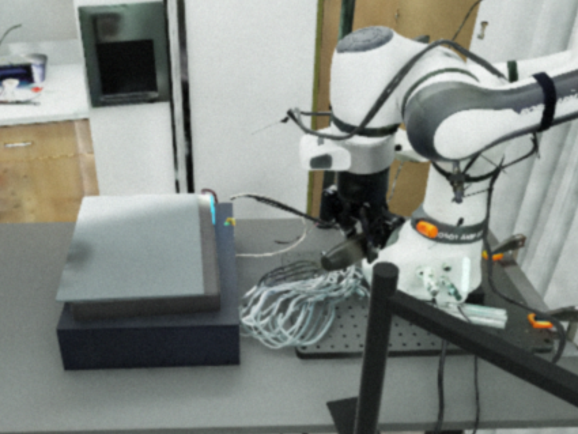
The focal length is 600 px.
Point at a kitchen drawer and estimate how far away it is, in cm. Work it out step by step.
Location: (26, 136)
Edges: (28, 123), (32, 159)
Apparent size = √((32 − 28)² + (159 − 123)²) = 36 px
True size ≈ 14.3 cm
Distance = focal length × true size / apparent size = 600 × 14.3 / 36 = 238.3 cm
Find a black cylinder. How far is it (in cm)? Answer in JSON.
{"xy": [351, 253], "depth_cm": 90.0}
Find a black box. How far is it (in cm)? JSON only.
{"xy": [135, 348], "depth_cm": 100.3}
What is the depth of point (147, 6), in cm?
201.0
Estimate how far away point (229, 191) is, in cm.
244.2
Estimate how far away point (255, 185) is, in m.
2.454
